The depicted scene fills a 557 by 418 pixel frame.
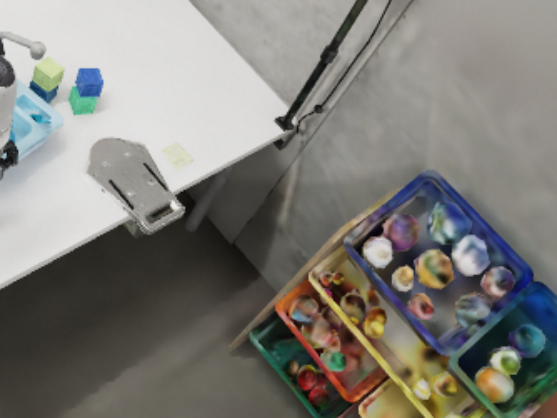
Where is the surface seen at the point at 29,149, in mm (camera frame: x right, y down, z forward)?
(-564, -136, 1510)

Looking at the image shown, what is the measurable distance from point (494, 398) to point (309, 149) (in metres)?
0.869

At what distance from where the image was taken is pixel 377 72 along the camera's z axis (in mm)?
1864

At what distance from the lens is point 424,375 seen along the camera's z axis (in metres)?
1.946

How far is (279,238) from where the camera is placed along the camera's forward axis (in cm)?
239.1

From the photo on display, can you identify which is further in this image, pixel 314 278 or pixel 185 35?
pixel 185 35

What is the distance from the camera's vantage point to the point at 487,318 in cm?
170.7

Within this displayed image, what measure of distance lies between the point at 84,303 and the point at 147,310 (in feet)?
0.694

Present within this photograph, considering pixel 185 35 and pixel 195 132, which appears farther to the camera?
pixel 185 35

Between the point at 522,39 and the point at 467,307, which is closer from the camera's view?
the point at 522,39

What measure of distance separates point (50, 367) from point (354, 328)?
35.52 inches

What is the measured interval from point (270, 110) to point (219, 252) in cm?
66.7

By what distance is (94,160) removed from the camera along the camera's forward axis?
1.652 metres

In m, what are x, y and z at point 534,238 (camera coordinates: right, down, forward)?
(0.615, 0.073, 1.787)

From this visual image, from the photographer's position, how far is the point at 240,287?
246.5cm

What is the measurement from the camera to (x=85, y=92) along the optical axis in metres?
1.699

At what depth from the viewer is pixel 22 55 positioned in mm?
1765
